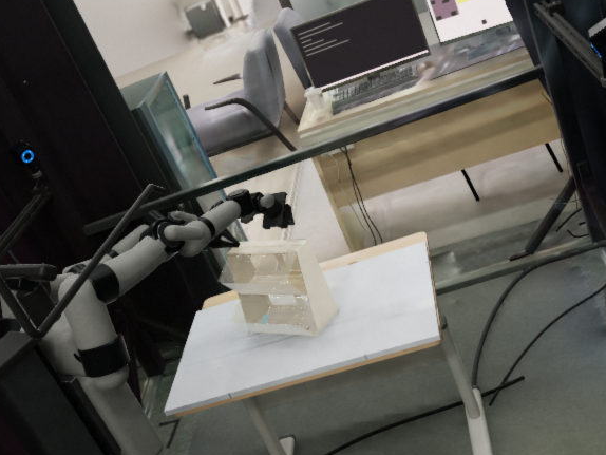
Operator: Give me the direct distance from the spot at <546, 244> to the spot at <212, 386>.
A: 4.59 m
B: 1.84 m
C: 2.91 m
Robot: B: 1.84 m
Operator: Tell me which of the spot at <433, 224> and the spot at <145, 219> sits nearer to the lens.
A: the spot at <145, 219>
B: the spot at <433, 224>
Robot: A: the spot at <145, 219>
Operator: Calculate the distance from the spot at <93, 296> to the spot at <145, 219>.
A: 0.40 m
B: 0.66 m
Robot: B: 0.66 m
